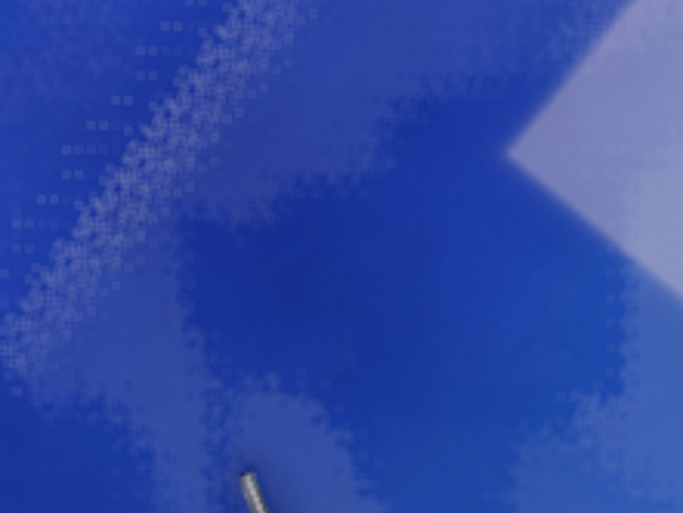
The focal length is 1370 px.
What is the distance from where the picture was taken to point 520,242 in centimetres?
24.3

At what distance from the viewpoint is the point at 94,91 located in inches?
9.61

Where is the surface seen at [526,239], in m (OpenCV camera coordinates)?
(0.033, -0.003, 0.243)

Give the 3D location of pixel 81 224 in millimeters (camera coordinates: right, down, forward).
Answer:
(-46, -6, 250)

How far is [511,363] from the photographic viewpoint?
248mm

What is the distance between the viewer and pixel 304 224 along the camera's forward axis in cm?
24.6

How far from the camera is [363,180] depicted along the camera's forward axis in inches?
9.57

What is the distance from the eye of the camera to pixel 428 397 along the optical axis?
9.89 inches

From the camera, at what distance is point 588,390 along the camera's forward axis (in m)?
0.25

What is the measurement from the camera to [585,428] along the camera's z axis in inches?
9.83

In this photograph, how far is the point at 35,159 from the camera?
0.25 meters
